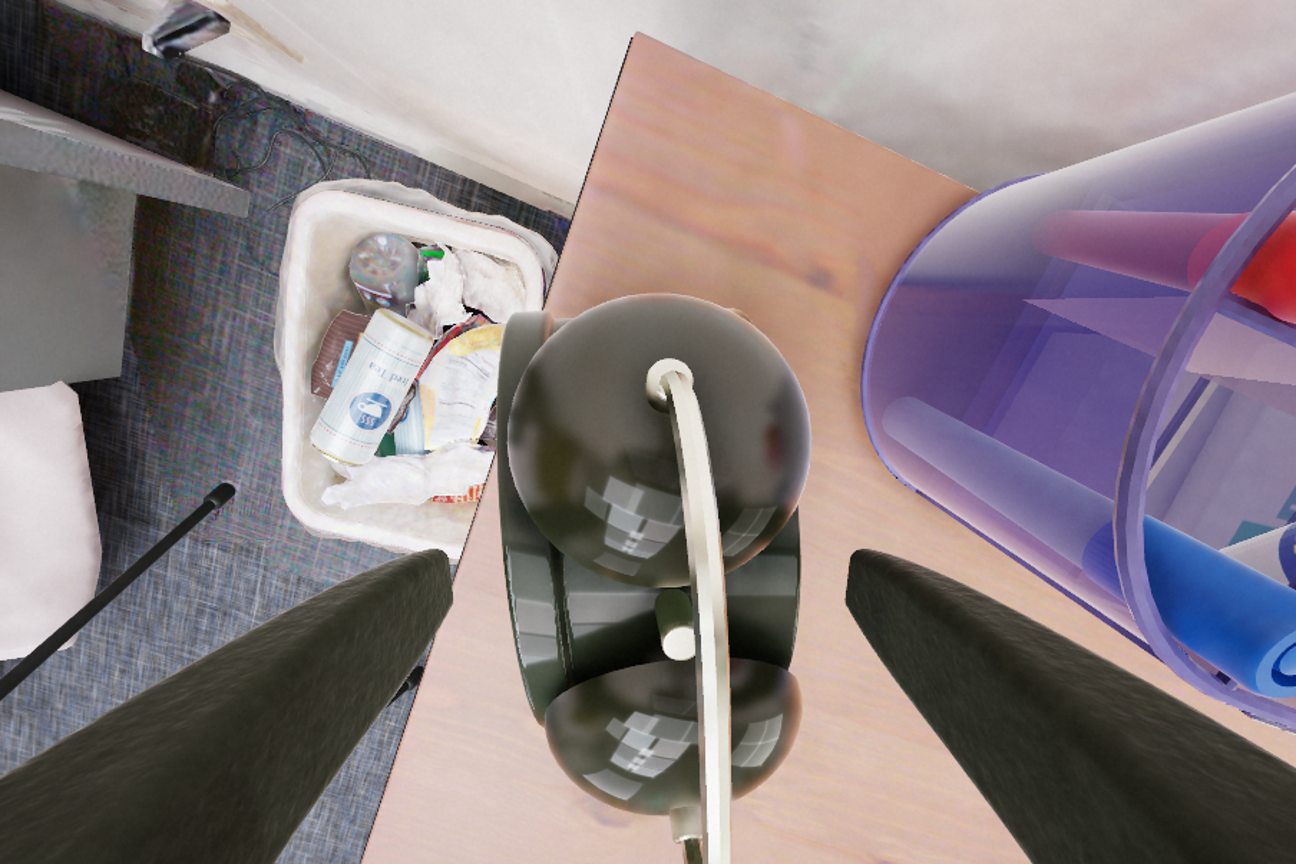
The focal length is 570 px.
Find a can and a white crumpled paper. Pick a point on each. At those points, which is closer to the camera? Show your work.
Can: at (379, 347), depth ≈ 50.5 cm
White crumpled paper: at (429, 482), depth ≈ 59.9 cm
Depths: 50.5 < 59.9
Closer to the camera: can
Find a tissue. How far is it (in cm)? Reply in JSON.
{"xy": [436, 311], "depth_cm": 54.8}
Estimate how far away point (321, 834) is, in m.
1.21
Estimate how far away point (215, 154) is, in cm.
82.1
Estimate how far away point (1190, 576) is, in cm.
8.7
